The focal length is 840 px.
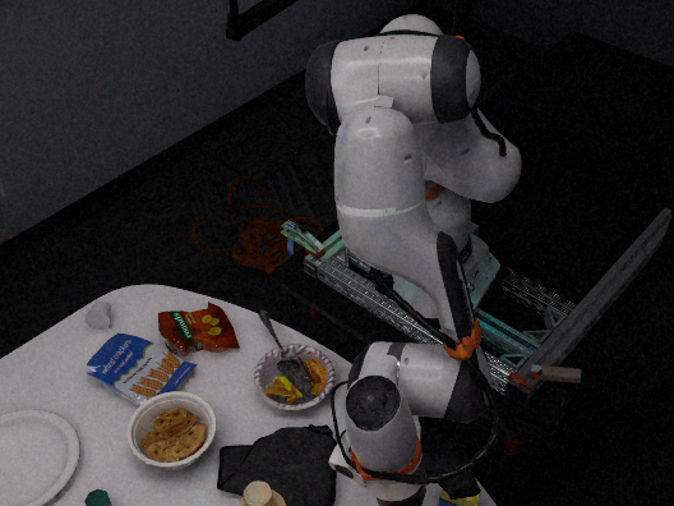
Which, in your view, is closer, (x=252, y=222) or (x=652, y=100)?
(x=652, y=100)

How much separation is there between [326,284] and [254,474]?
16.22 inches

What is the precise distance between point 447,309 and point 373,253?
0.386ft

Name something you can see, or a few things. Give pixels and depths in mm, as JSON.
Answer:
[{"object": "red chips bag", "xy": [197, 337], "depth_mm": 1631}, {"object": "blue snack bag", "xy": [138, 360], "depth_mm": 1616}, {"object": "metal cake server", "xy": [298, 382], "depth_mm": 1560}]

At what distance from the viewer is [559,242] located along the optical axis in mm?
1737

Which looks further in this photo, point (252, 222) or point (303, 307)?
point (252, 222)

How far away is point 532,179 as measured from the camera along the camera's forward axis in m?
1.877

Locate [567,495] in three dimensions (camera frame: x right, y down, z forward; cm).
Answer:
(61.3, 64.4, 226.2)

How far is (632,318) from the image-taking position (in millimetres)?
2713

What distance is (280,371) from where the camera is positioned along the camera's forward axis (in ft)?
5.176

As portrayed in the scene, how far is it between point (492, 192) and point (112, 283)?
183.3 centimetres

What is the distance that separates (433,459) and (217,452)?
0.493 metres

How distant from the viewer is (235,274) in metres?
2.850

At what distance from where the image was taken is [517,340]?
1.523m

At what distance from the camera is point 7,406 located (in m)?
1.564

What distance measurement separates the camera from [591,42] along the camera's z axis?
2.266 meters

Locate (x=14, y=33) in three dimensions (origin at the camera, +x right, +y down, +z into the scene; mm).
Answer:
(-974, -661, 2517)
